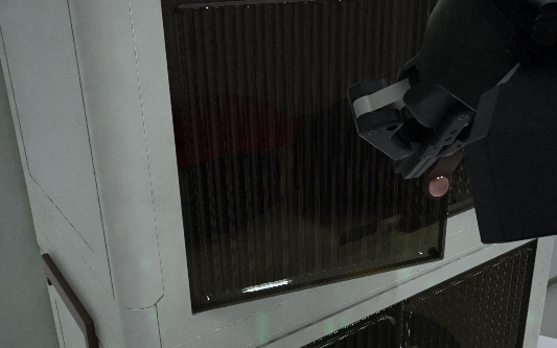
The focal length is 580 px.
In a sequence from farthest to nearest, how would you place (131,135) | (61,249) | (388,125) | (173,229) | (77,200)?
(61,249) → (77,200) → (173,229) → (131,135) → (388,125)

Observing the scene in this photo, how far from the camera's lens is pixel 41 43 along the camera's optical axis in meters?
0.378

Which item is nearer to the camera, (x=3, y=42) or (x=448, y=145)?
(x=448, y=145)

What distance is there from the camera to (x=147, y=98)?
32.2 cm

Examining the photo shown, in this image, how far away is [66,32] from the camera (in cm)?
31.9

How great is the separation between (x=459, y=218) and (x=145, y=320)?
295 millimetres

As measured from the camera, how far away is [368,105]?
295 millimetres

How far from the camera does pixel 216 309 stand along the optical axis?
0.391 metres

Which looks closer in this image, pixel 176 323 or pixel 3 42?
pixel 176 323

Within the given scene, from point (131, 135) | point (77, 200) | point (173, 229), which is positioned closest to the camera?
point (131, 135)

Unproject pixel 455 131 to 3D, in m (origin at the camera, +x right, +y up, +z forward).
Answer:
(0.092, 0.022, 0.305)

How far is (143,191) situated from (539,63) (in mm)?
219

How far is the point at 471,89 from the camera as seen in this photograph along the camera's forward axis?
0.816ft

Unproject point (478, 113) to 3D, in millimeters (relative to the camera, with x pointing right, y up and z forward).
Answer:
(72, 22, 211)

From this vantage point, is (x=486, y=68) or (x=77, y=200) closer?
(x=486, y=68)

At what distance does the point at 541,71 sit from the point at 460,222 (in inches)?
12.92

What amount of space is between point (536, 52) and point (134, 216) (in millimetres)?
230

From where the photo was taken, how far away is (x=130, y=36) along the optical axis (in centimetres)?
30.7

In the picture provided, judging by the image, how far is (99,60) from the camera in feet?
1.000

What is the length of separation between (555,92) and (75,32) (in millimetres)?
233

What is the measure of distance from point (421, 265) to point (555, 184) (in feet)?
1.060

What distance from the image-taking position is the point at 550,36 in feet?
0.629

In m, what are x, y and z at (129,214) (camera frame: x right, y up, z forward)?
(-0.087, -0.024, 0.336)
